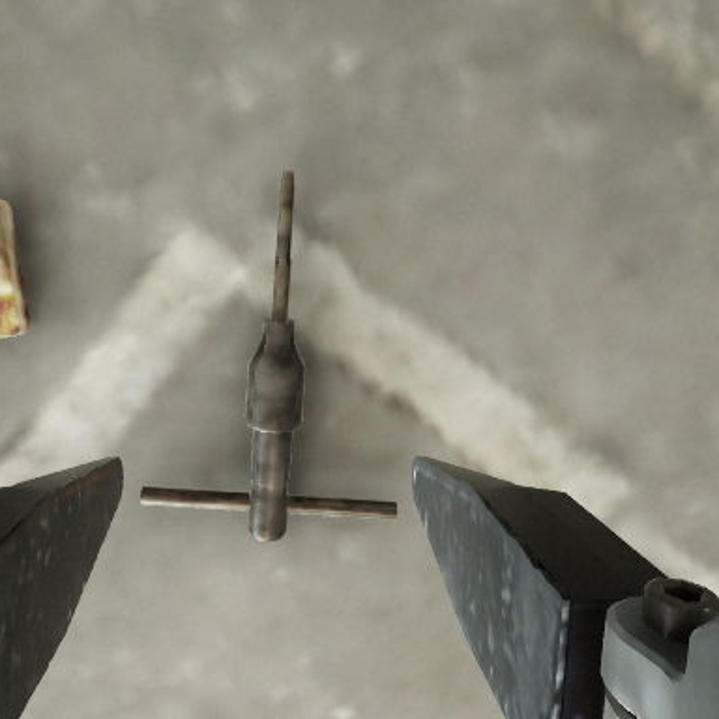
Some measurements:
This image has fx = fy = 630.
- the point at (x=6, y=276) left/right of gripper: left
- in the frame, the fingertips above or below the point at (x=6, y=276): below
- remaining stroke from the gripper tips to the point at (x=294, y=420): 6.4 cm
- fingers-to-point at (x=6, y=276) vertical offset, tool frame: 3.3 cm up
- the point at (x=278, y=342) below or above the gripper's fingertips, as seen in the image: above
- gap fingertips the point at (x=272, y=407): 6.1 cm
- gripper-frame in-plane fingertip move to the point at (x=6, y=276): 7.6 cm left, 3.3 cm up
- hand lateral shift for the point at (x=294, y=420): 0.7 cm right
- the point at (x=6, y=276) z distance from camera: 18.0 cm
